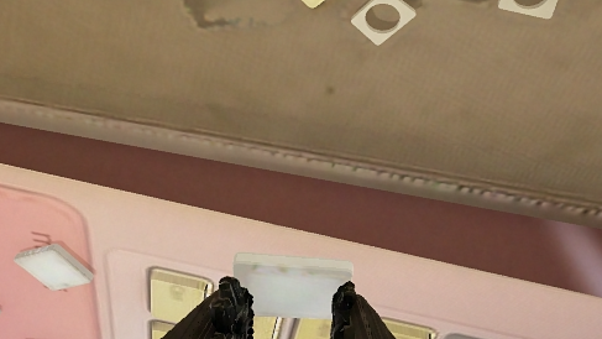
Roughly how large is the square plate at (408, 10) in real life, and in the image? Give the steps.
Physical size ≈ 1.0 cm
Opposite edges: (363, 33), (402, 0)
Size in the image = sqrt((402 - 363)^2 + (33 - 0)^2) = 51 px
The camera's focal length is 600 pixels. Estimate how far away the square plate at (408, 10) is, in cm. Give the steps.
Depth = focal length * physical size / size in the image = 600 * 1.0 / 51 = 11.8 cm
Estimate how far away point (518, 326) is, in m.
0.14
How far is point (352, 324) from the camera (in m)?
0.08
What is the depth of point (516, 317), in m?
0.14
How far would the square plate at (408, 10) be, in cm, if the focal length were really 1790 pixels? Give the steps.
Depth = focal length * physical size / size in the image = 1790 * 1.0 / 51 = 35.1 cm
